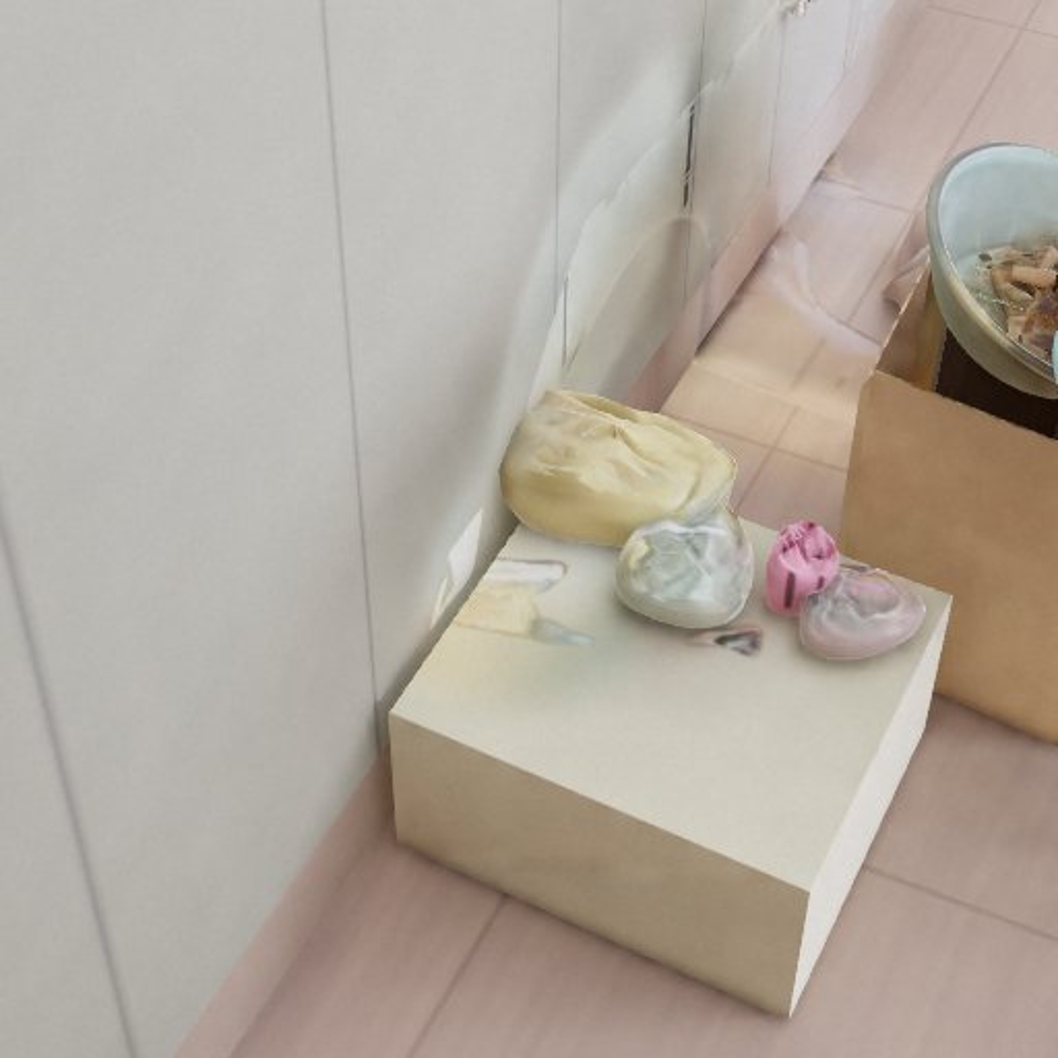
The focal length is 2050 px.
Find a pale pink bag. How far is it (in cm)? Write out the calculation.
Pixel: (883, 606)
Edges: (800, 610), (923, 610)
Apparent size = 923 − 800 = 123 px
True size ≈ 13.0 cm
Depth = focal length × true size / apparent size = 2050 × 13.0 / 123 = 216.7 cm
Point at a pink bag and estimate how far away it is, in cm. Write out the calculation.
Pixel: (800, 546)
Edges: (783, 614), (818, 526)
Apparent size = √((818 − 783)² + (614 − 526)²) = 95 px
True size ≈ 10.1 cm
Depth = focal length × true size / apparent size = 2050 × 10.1 / 95 = 217.9 cm
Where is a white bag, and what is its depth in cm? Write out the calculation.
Pixel: (689, 558)
Edges: (618, 589), (751, 557)
Apparent size = √((751 − 618)² + (589 − 557)²) = 137 px
True size ≈ 15.2 cm
Depth = focal length × true size / apparent size = 2050 × 15.2 / 137 = 227.4 cm
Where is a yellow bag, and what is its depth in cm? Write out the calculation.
Pixel: (625, 468)
Edges: (507, 446), (714, 507)
Apparent size = √((714 − 507)² + (507 − 446)²) = 216 px
True size ≈ 23.6 cm
Depth = focal length × true size / apparent size = 2050 × 23.6 / 216 = 224.0 cm
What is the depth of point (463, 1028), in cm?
209.5
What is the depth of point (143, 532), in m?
1.552
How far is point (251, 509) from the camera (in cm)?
171.0
